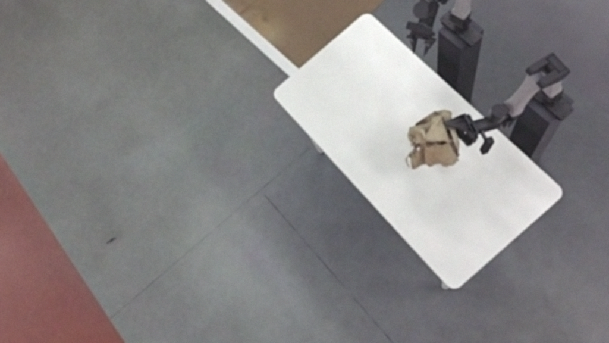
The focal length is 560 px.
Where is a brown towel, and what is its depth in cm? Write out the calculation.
Pixel: (436, 152)
Edge pixels: (430, 113), (432, 166)
Size in pixels = √((432 - 430)² + (166 - 113)²) = 53 px
Real size ≈ 20.6 cm
Distance = focal length × real size / size in pixels = 560 × 20.6 / 53 = 217.7 cm
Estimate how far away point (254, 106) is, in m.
3.532
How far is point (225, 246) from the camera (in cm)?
330.9
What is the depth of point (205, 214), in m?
3.396
